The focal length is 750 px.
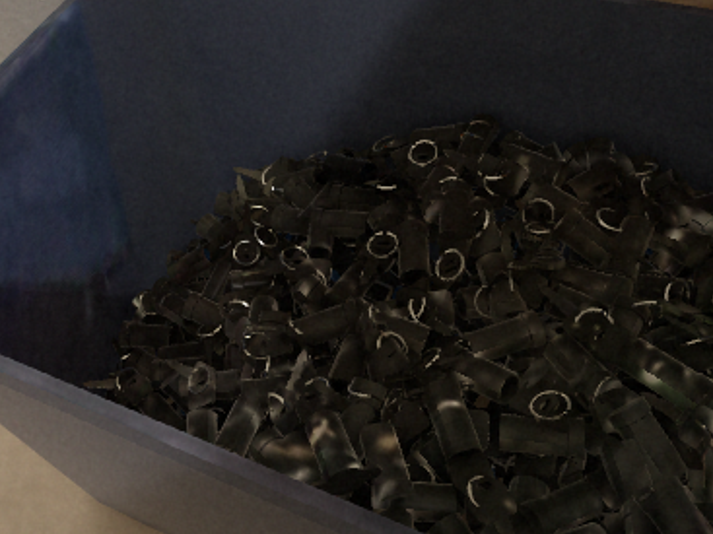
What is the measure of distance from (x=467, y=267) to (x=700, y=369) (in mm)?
207

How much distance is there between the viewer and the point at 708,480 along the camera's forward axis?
0.406 meters

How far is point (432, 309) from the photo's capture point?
0.505m

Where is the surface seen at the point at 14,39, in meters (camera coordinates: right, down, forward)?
(-0.303, -0.201, 0.644)

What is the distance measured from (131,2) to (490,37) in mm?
285

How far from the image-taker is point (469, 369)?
1.539ft

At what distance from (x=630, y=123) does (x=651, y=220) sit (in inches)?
2.99

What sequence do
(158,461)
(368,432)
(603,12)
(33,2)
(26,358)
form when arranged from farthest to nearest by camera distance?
(33,2), (26,358), (603,12), (368,432), (158,461)

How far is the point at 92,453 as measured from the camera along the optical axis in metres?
0.471

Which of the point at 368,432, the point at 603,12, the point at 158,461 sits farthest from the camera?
the point at 603,12

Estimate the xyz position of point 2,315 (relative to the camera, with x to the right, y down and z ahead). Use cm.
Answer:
(-26.7, 3.7, 54.1)

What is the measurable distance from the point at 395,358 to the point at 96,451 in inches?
7.83

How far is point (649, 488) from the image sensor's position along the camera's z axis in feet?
1.278

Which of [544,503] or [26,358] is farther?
[26,358]

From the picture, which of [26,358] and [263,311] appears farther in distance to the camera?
[26,358]

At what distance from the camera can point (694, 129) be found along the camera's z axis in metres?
0.553

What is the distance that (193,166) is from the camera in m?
0.742

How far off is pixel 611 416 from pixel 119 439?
0.278m

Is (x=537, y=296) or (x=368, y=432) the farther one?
(x=537, y=296)

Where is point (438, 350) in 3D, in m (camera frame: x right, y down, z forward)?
(0.050, 0.053, 0.480)

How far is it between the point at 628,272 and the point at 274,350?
23.8cm

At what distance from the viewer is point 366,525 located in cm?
30.2

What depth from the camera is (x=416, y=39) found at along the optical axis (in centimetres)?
58.3
